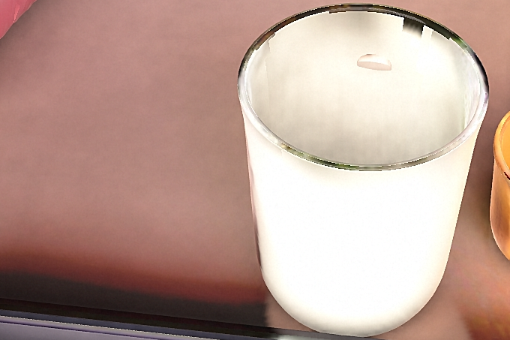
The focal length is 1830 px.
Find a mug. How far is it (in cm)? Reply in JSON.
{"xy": [327, 209], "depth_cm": 62.3}
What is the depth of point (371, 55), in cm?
67.4
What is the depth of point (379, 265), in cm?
64.3
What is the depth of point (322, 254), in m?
0.641
